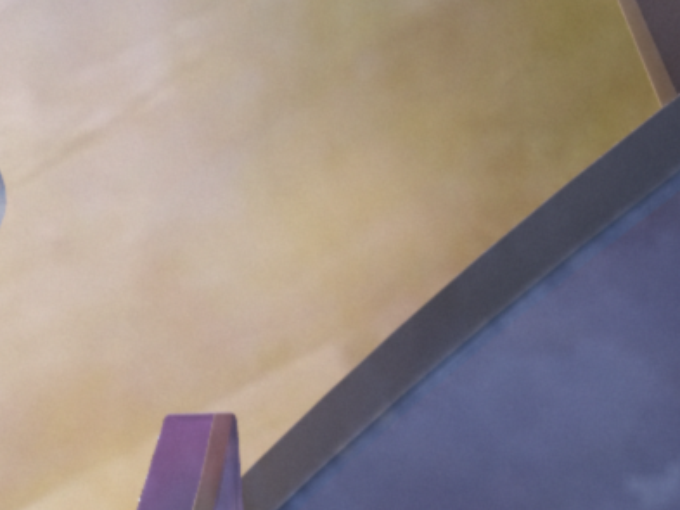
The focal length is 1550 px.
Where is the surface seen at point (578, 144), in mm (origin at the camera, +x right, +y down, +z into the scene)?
(148, -69, 954)

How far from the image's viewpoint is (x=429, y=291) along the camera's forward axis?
3.297 ft

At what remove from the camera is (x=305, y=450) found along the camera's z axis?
18.9 centimetres

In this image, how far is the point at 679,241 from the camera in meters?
0.17

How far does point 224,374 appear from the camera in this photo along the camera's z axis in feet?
3.40

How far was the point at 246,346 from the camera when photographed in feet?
3.37

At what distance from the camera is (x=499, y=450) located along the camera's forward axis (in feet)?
0.59

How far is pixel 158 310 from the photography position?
1015 millimetres

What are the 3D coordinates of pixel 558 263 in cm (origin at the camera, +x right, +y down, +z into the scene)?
(2.4, 0.1, 16.9)

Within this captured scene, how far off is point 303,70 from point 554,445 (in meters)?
0.77

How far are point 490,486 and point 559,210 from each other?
0.111ft

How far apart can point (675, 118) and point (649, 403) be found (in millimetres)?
33

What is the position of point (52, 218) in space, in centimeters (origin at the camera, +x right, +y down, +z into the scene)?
(-18.0, -2.3, 98.5)

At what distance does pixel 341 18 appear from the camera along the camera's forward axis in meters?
0.92

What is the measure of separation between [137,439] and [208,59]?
0.926ft

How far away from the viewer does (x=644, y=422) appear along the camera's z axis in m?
0.18
